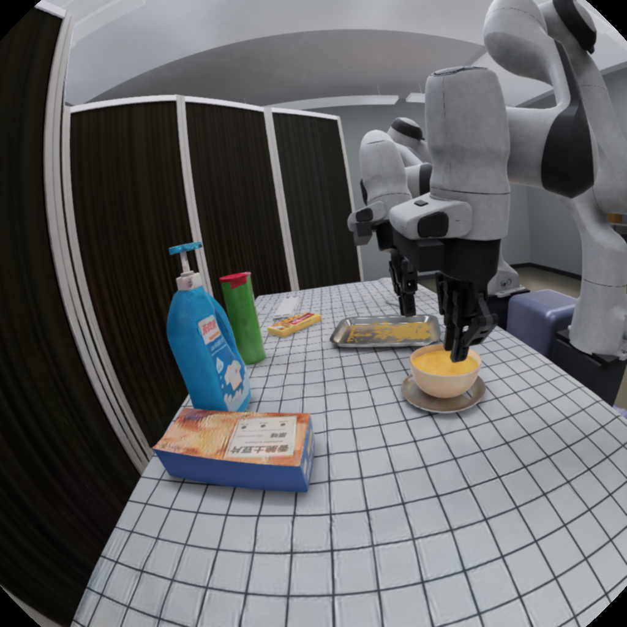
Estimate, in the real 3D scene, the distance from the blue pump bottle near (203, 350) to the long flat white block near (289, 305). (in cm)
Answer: Approximately 68.0 centimetres.
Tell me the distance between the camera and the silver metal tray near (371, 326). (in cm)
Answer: Approximately 74.9 centimetres.
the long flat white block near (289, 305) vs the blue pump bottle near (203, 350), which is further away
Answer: The long flat white block.
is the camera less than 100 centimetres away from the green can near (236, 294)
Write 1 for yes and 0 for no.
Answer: 1
